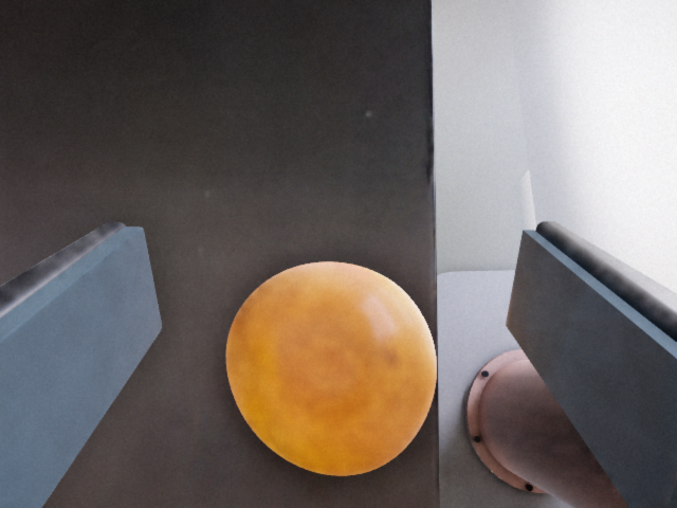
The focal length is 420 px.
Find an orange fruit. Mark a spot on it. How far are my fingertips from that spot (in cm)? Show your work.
Where the fingertips would meet: pixel (332, 279), depth ≈ 8.0 cm
Orange fruit: pixel (341, 413), depth ≈ 7.5 cm
Forward = object depth - fingertip depth = 7.5 - 8.0 = -0.5 cm
Right of the fingertips ≈ 0.2 cm
Down from the fingertips ≈ 2.4 cm
Straight-line distance = √(forward² + right² + down²) = √((-0.5)² + 0.2² + 2.4²) = 2.5 cm
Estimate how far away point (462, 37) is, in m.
0.897
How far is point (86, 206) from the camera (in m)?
0.121
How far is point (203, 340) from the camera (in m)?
0.111
